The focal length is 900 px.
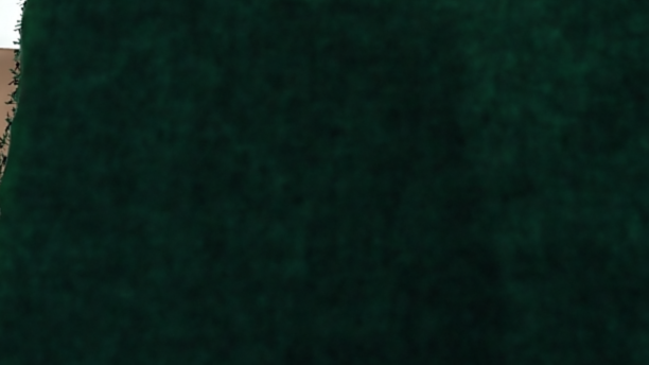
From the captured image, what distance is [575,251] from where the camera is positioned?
0.249 feet

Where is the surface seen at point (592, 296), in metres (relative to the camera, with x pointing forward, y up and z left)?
(0.075, -0.010, -0.023)

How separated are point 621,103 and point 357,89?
24 millimetres

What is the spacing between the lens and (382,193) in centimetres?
7.8

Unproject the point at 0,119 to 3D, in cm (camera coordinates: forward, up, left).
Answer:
(14.6, 1.0, 5.2)

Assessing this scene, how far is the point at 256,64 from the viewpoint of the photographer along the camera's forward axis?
0.081 meters

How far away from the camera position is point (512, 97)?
8.0 centimetres

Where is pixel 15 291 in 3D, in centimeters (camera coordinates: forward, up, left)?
(7.6, -0.9, 2.6)

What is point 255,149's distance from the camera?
0.259 ft

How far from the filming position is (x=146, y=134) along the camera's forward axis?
80 mm

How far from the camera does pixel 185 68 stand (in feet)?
0.267

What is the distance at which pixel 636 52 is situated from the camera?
3.19 inches

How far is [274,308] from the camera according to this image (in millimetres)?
75

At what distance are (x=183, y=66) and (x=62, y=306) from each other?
2.3 centimetres
